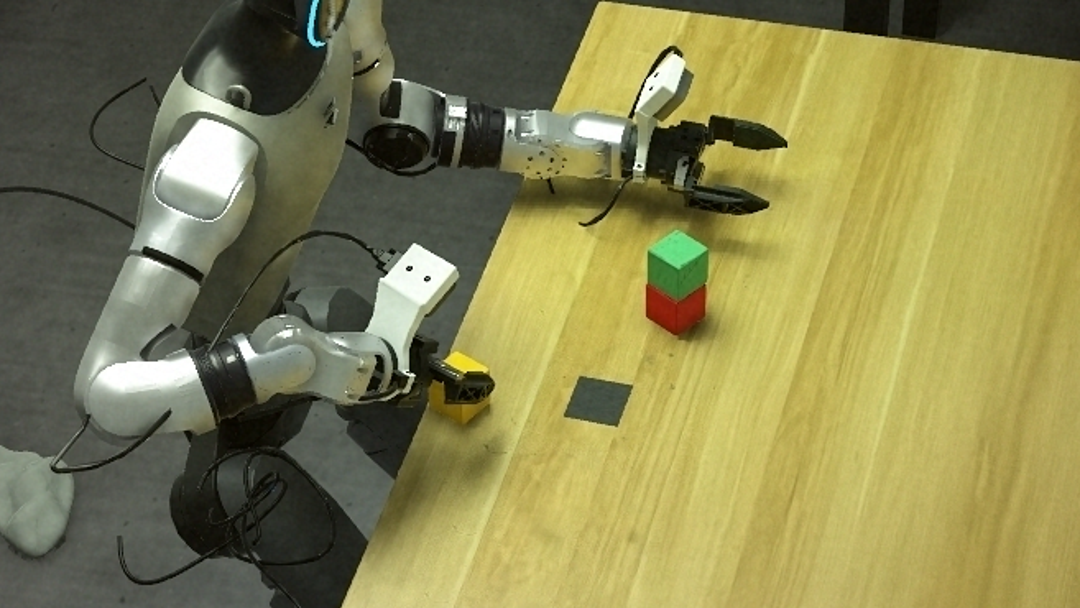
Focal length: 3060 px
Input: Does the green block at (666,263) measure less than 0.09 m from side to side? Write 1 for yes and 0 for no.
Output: 1
